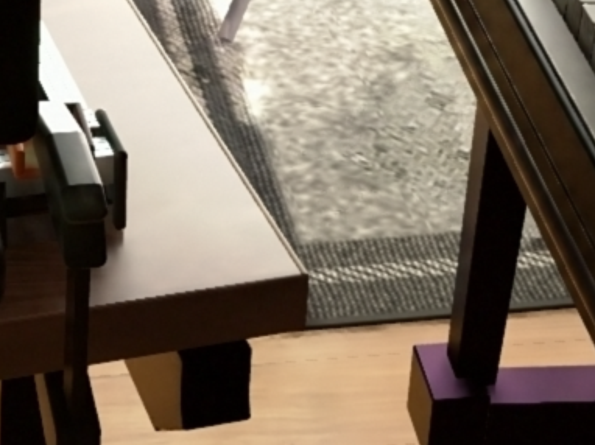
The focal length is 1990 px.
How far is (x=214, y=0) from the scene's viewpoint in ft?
8.496

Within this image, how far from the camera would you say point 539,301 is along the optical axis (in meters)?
2.072

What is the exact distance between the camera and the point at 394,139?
232.6 centimetres

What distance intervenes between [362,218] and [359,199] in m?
0.037

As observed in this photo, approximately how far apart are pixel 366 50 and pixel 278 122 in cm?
21.5

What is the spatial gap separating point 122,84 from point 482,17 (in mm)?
260

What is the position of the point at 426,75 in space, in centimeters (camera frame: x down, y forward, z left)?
(-18.3, 245.5, -15.9)

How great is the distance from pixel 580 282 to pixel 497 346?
0.797 metres

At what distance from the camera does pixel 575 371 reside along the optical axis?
1781 millimetres

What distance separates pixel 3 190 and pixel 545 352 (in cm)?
128.2

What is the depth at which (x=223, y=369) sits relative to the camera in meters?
0.815

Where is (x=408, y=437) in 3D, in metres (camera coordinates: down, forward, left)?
(0.205, 1.890, -0.106)

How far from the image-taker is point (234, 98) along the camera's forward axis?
2.384 m

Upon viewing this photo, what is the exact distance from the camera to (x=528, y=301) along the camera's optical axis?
2.071 m

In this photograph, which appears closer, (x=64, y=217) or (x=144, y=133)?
(x=64, y=217)

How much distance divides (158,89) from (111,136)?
0.381 feet

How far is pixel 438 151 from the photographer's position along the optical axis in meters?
2.308

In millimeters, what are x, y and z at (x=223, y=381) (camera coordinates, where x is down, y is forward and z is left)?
(66, 819, 30)

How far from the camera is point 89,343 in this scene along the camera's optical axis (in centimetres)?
79.2
